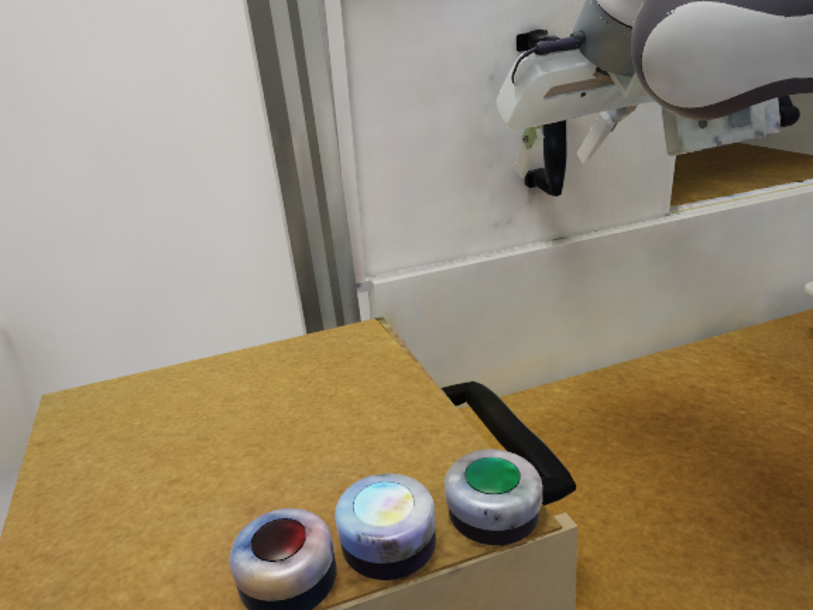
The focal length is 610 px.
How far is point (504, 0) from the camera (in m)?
0.741
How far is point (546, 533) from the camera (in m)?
0.449
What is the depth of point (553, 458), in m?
0.604
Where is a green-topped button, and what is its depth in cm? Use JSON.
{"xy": [494, 511], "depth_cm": 42.8}
